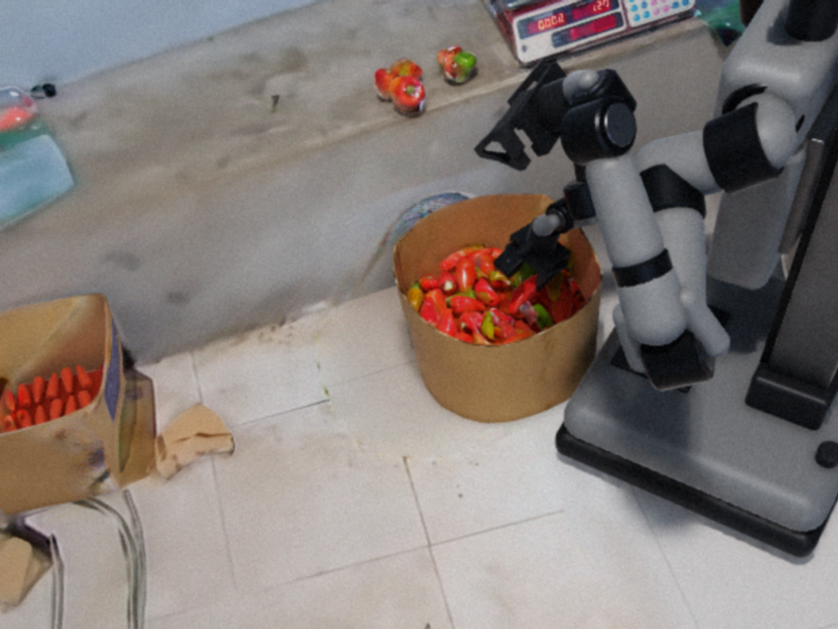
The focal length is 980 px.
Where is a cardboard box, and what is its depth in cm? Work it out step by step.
Pixel: (38, 465)
Opposite edges: (13, 309), (54, 504)
Apparent size = √((54 - 13)² + (504 - 309)²) = 199 px
Physical size ≈ 42.9 cm
Distance from the camera = focal length × physical size / apparent size = 980 × 42.9 / 199 = 211.3 cm
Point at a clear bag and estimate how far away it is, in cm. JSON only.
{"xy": [15, 111], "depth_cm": 210.2}
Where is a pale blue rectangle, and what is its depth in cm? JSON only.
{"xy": [6, 195], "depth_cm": 200.2}
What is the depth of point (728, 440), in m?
1.706
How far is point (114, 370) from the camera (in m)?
1.994
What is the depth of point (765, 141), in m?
1.156
